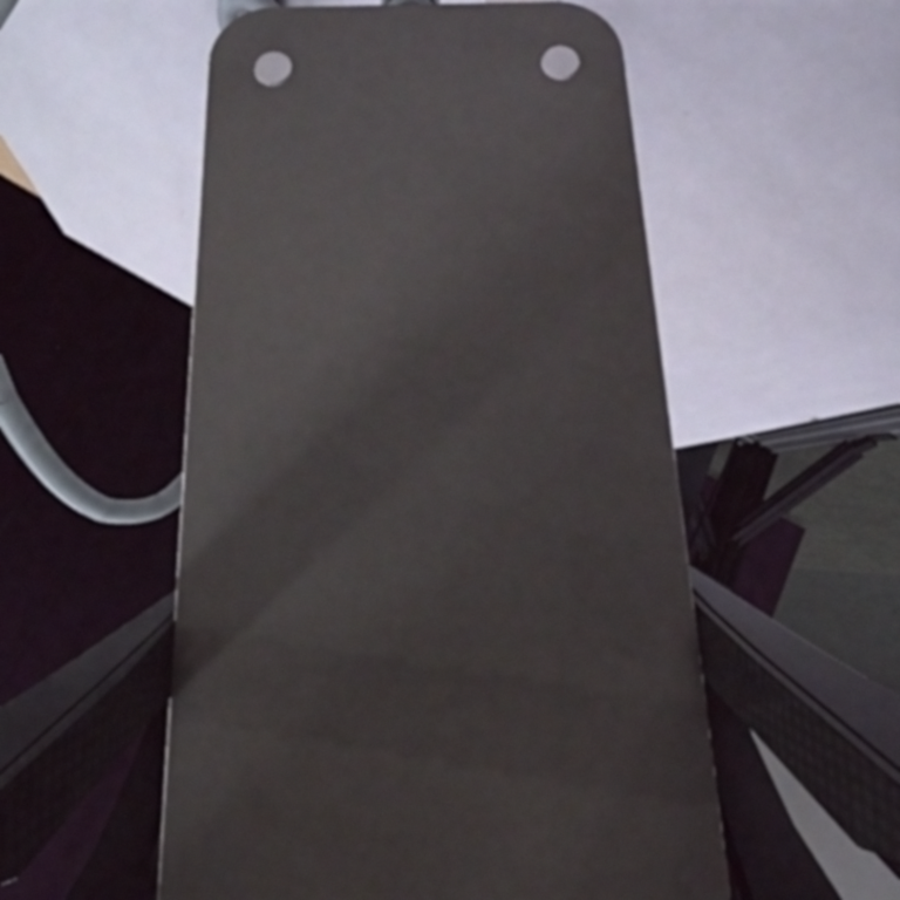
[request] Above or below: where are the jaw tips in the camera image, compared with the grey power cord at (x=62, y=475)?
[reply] Below.
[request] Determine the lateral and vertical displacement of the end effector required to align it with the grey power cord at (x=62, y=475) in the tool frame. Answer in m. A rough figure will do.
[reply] Left 0.10 metres, then down 0.02 metres.
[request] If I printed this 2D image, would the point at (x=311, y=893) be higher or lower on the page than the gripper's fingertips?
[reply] Lower.
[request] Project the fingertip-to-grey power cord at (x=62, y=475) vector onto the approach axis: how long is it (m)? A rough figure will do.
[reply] 0.07 metres.
